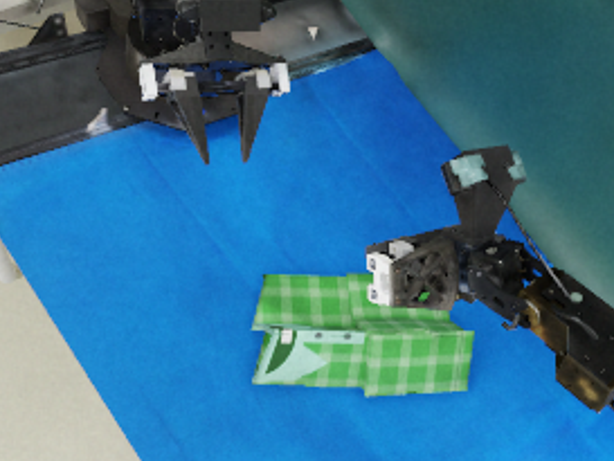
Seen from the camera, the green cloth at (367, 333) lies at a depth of 884mm.
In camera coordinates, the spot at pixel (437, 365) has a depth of 914mm.
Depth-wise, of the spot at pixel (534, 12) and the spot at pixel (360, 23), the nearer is the spot at pixel (534, 12).
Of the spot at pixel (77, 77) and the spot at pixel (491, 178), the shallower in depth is the spot at pixel (491, 178).
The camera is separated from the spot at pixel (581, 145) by 1018mm.
